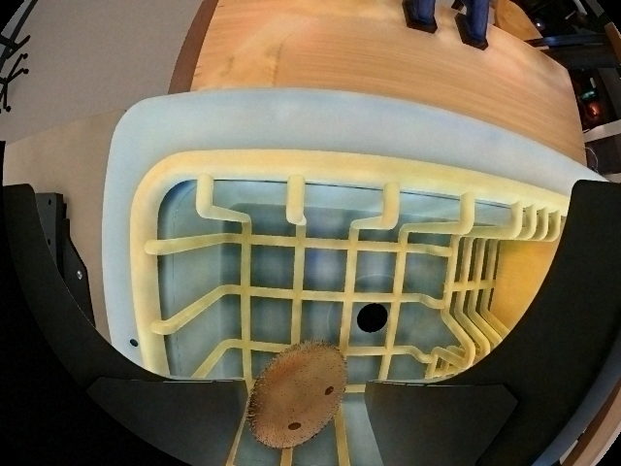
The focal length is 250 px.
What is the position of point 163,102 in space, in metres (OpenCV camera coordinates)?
(-0.050, -0.044, 0.068)

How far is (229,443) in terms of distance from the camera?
0.071 meters

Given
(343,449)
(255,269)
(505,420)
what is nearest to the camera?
(505,420)

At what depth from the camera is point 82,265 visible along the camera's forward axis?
6.81 inches

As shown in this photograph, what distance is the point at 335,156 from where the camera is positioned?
6.1 cm

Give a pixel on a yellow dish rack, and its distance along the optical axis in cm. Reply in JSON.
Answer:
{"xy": [534, 257], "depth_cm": 8.2}

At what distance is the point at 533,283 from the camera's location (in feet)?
0.264

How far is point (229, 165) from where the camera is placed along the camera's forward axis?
0.061 meters

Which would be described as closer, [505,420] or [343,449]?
[505,420]

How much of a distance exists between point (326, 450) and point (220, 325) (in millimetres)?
85

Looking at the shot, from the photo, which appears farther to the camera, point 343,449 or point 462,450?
point 343,449

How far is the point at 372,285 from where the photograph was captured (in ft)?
0.413

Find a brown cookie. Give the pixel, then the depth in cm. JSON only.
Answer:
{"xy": [319, 382], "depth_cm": 8.5}

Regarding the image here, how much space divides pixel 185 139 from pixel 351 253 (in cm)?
8.3

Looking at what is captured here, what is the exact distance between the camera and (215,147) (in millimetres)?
69

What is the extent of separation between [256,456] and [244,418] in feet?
0.071

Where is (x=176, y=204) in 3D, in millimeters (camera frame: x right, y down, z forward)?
(-43, -9, 73)

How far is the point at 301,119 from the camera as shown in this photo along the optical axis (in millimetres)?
69

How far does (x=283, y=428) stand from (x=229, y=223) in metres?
0.096
